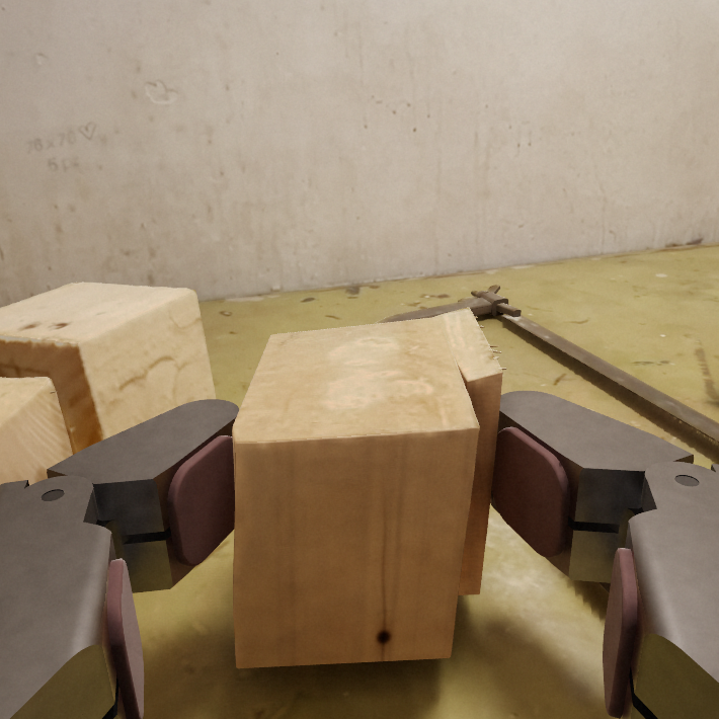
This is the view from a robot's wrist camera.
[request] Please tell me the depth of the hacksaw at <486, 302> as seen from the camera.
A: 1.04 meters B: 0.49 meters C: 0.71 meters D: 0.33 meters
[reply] B: 0.49 meters
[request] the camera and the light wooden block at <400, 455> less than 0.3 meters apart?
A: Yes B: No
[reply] A: Yes
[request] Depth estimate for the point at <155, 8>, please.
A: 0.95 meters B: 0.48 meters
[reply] B: 0.48 meters
